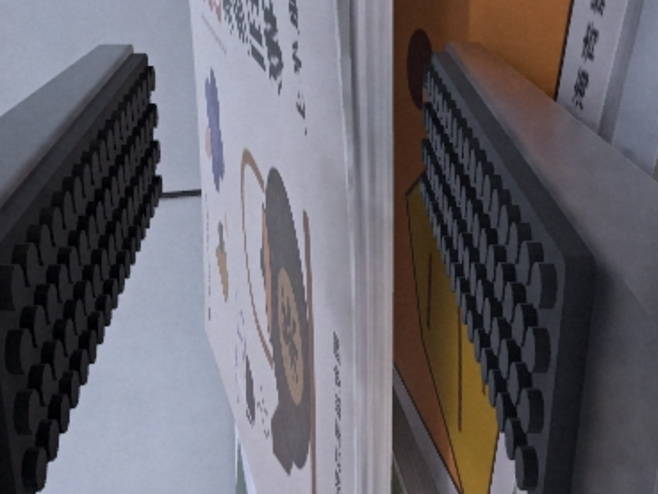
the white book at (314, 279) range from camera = 17.1 cm.
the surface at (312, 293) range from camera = 17.4 cm.
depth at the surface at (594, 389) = 6.4 cm.
